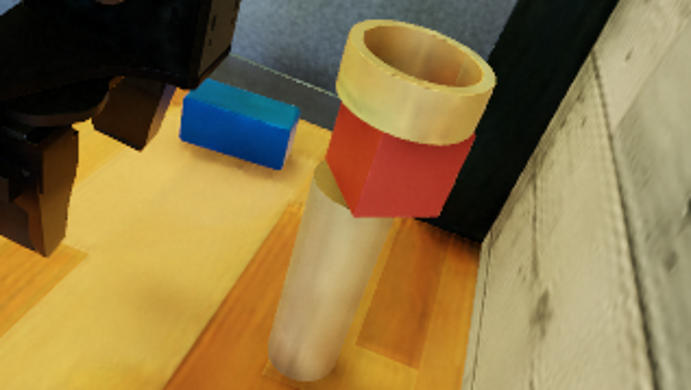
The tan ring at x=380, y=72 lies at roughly 5.5 inches from the camera.
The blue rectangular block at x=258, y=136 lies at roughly 12.4 inches from the camera.
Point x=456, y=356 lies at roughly 9.8 inches from the camera.
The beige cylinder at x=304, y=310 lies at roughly 7.7 inches from the camera.
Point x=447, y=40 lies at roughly 6.6 inches from the camera.
